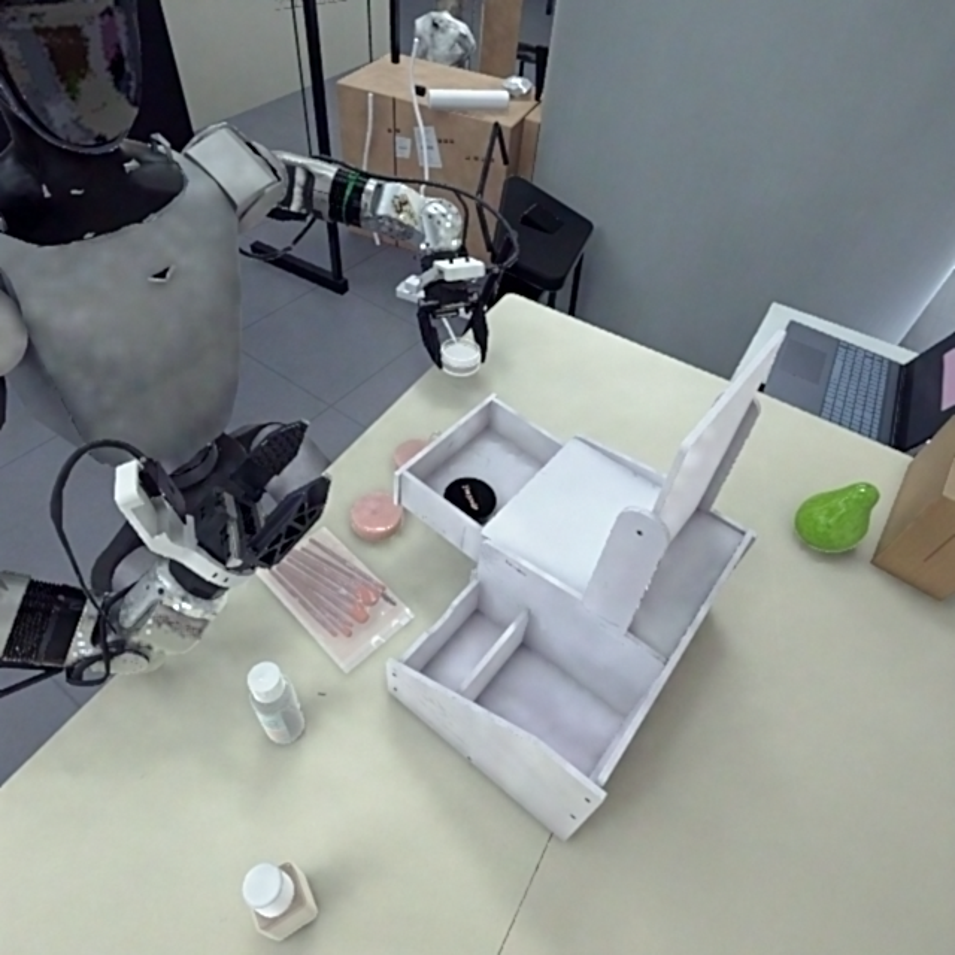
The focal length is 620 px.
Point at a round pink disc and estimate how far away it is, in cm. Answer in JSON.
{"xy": [375, 514], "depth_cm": 65.8}
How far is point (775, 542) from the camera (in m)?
0.698
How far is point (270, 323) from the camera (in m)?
2.125
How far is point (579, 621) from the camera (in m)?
0.500
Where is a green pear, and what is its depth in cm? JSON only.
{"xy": [818, 521], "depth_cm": 67.4}
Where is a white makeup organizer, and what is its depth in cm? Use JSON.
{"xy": [549, 642], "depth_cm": 55.3}
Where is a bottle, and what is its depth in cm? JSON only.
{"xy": [287, 725], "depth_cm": 49.2}
